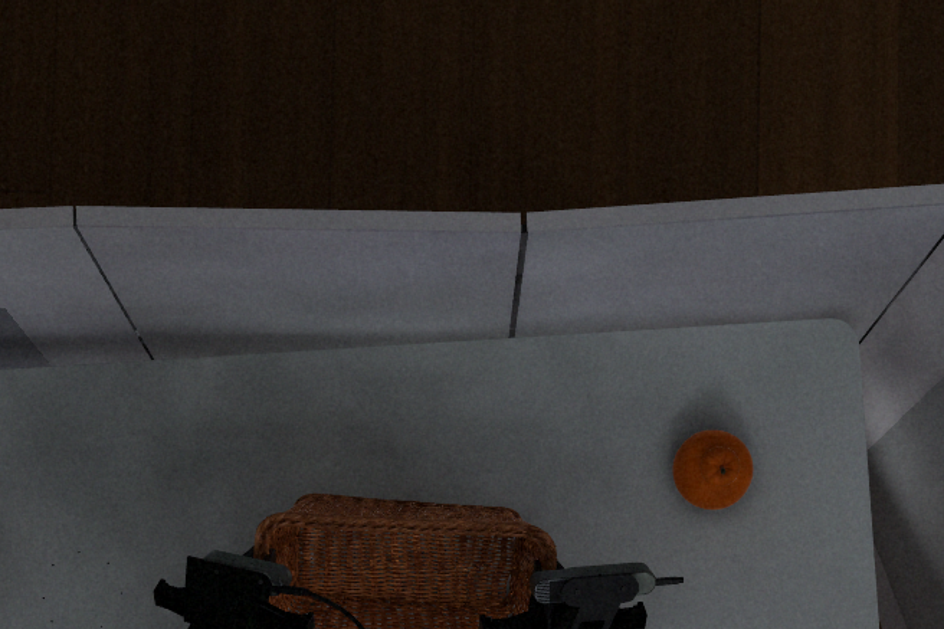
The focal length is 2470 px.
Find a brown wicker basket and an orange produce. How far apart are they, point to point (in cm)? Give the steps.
Brown wicker basket: at (341, 510), depth: about 247.4 cm
Orange produce: at (708, 459), depth: about 254.4 cm
Difference across the image: about 38.1 cm
Depth difference = 254.4 - 247.4 = 7.0 cm
Straight-line distance = sqrt(difference across the image^2 + depth difference^2) = sqrt(38.1^2 + 7.0^2) = 38.7 cm
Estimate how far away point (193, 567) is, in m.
2.35
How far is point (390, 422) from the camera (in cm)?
263.2
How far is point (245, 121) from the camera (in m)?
3.42
